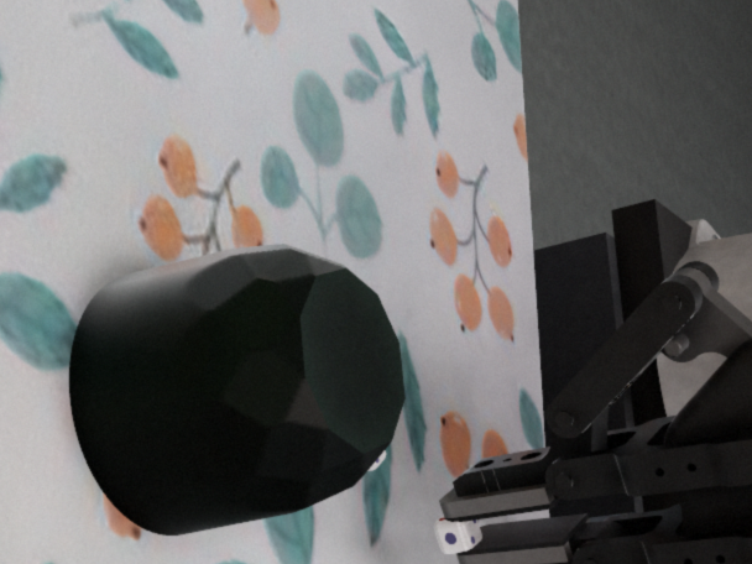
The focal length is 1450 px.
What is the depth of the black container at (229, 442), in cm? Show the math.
Physical size ~ 9.0 cm
Opposite edges: (73, 418), (400, 353)
Size in pixels = sqrt((400 - 73)**2 + (418 - 353)**2) = 333 px
Distance = focal length * physical size / size in pixels = 1450 * 9.0 / 333 = 39.2 cm
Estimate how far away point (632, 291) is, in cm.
71.6
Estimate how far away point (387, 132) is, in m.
0.56
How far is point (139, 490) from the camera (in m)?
0.39
